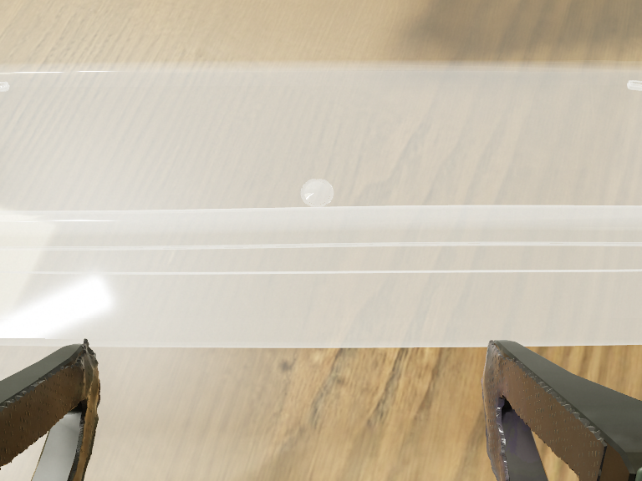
[request] Need depth of the point at [619, 397] from the camera.
[reply] about 5.2 in
[request] Is the point at [265, 447] further away from the camera than the point at [505, 412]?
[reply] yep
[request] What's the straight distance from the point at [575, 443] over to the point at [619, 397]?
[reply] about 0.5 in
[request] What's the depth to the point at [575, 443]?
[reply] about 4.9 in
[request] Any idea how far the point at [415, 433] is from the point at [407, 401]?
[reply] about 0.4 in
[request] how far away is the point at [338, 450] from the camera in this shot
[reply] about 8.9 in
